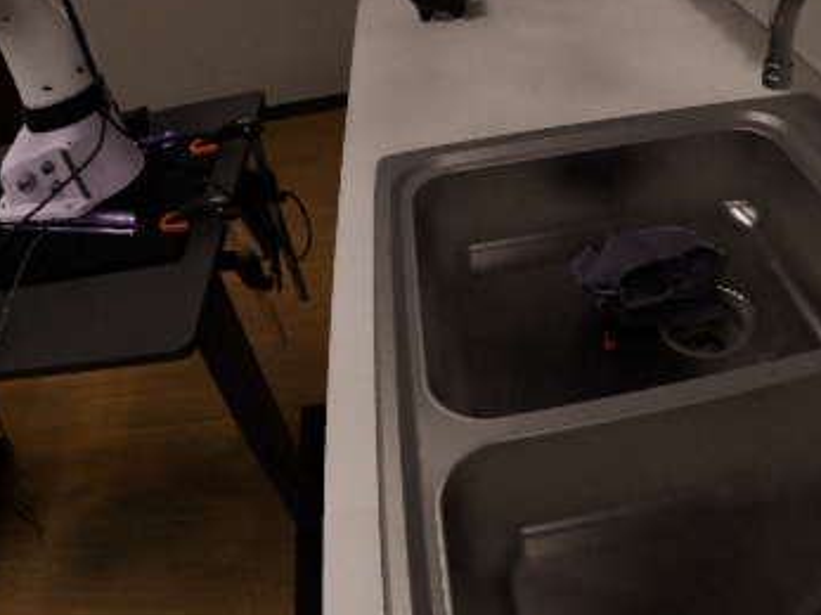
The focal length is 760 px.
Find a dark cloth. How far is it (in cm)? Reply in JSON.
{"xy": [654, 261], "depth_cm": 73.5}
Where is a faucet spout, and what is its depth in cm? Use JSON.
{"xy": [786, 8], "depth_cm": 48.0}
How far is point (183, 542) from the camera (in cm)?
138.2
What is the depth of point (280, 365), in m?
1.813
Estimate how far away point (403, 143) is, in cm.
89.8
